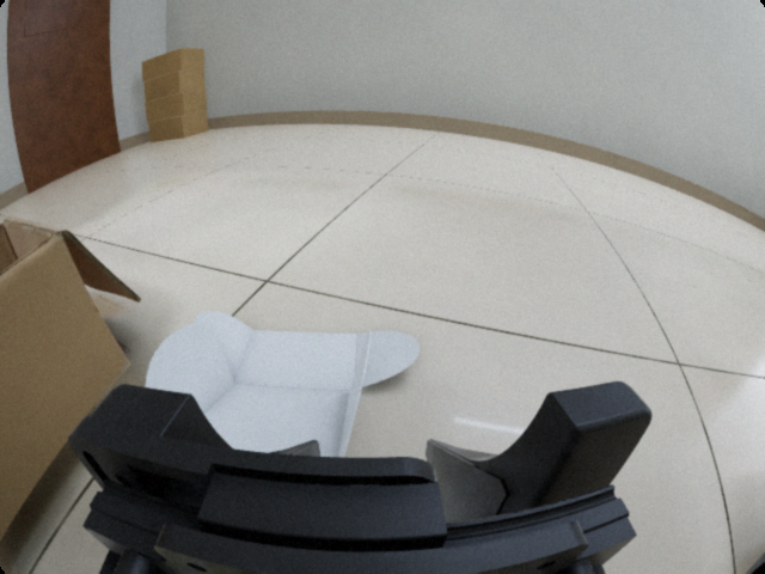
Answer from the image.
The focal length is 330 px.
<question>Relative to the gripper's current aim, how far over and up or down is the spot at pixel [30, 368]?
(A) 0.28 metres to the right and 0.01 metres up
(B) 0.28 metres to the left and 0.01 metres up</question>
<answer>(B)</answer>
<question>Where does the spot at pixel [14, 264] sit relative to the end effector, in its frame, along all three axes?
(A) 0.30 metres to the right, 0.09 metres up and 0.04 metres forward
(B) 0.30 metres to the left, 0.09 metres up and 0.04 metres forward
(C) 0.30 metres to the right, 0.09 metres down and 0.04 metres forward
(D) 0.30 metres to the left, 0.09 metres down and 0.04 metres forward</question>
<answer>(B)</answer>
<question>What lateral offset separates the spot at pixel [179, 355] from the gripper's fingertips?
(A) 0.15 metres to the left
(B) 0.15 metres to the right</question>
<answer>(A)</answer>
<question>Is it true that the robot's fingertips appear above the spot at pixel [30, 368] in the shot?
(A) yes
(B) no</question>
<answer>(B)</answer>
